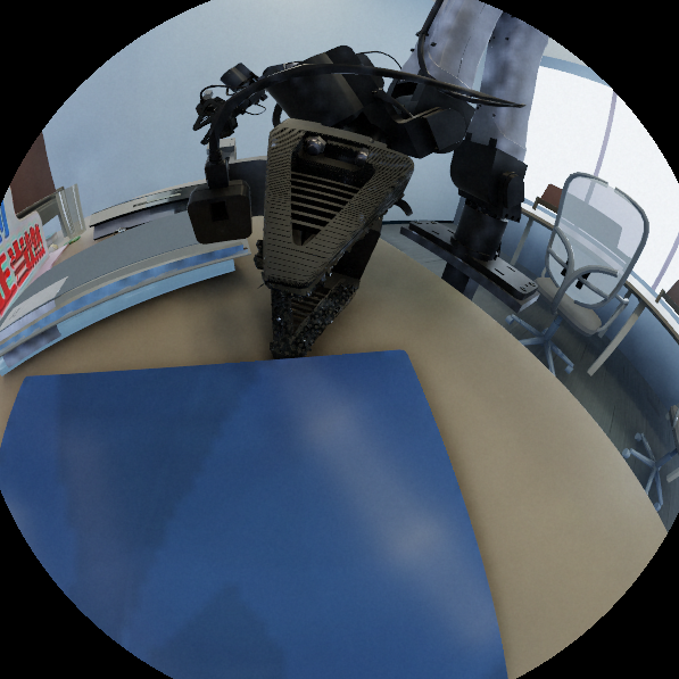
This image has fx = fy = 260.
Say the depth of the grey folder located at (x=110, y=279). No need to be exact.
0.15 meters

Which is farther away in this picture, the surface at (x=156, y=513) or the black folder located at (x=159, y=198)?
the black folder located at (x=159, y=198)

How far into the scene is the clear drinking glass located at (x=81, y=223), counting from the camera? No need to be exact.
0.34 meters

